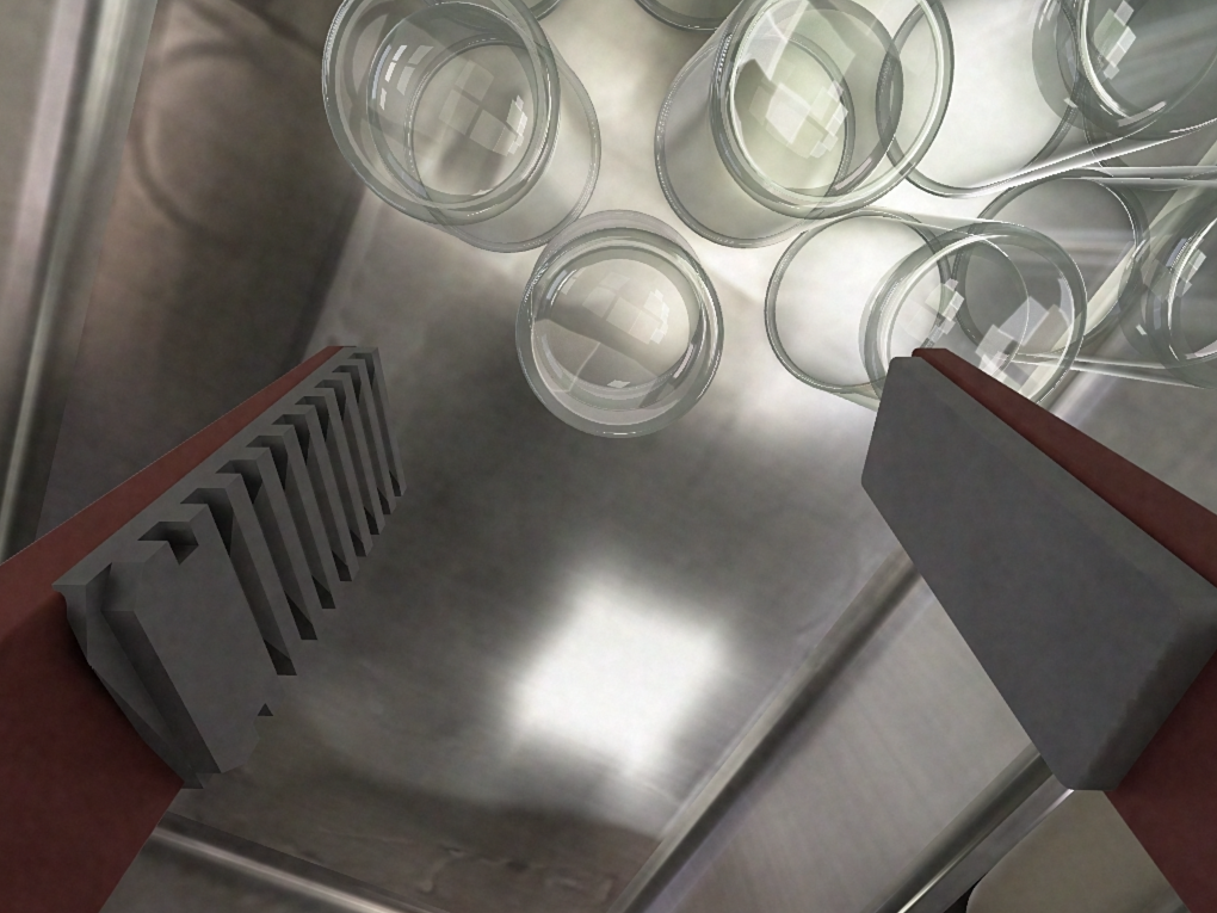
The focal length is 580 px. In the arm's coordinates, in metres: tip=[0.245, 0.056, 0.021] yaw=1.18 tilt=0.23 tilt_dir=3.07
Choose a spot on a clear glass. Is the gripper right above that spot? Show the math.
Clear glass: at (595, 308)
Going straight down, the gripper lands at: (643, 367)
Offset right in the picture ≈ -0.009 m
Offset up in the picture ≈ 0.011 m
Picture right, in the arm's axes = (cos(yaw), sin(yaw)) = (cos(1.18), sin(1.18)) = (0.381, 0.925)
Picture up, in the arm's axes = (-sin(yaw), cos(yaw)) = (-0.925, 0.381)
Move = offset right × picture right + offset up × picture up = -0.009 × (0.381, 0.925) + 0.011 × (-0.925, 0.381) = (-0.014, -0.004) m
Goal = tip + move = (0.245, 0.056) + (-0.014, -0.004) = (0.231, 0.052) m
Length of the move = √((-0.014)² + (-0.004)²) = 0.015 m
Lined up (within 0.02 m)? 0.015 < 0.02, so yes
